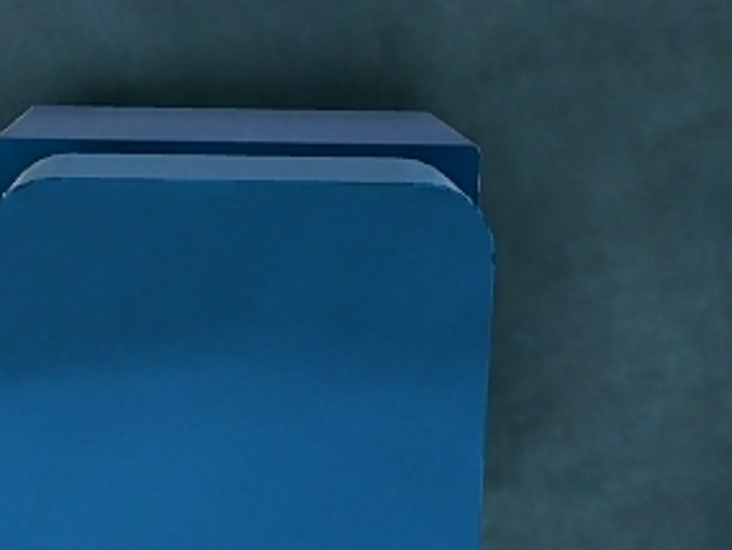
Looking at the image, how far left or right of the fingertips is the blue block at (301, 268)?
Answer: Right by 6mm
vertical gripper-frame offset to the blue block?
Answer: Up by 6mm
